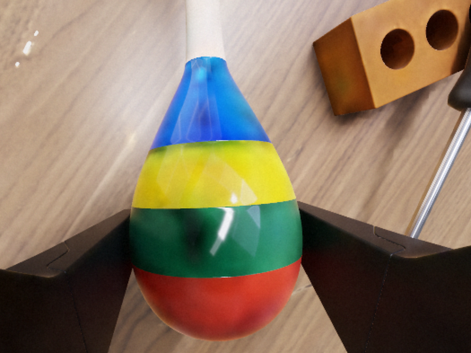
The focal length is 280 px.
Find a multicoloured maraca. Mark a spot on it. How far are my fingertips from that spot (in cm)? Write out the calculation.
Where the fingertips would meet: at (206, 218), depth ≈ 11.2 cm
Multicoloured maraca: at (214, 221), depth ≈ 7.3 cm
Forward = object depth − fingertip depth = 7.3 − 11.2 = -3.9 cm
Right of the fingertips ≈ 0.1 cm
Down from the fingertips ≈ -0.3 cm
Distance = √(forward² + right² + down²) = √((-3.9)² + 0.1² + (-0.3)²) = 3.9 cm
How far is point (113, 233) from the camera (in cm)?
8.3
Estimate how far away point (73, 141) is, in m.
0.171
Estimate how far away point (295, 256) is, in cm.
8.3
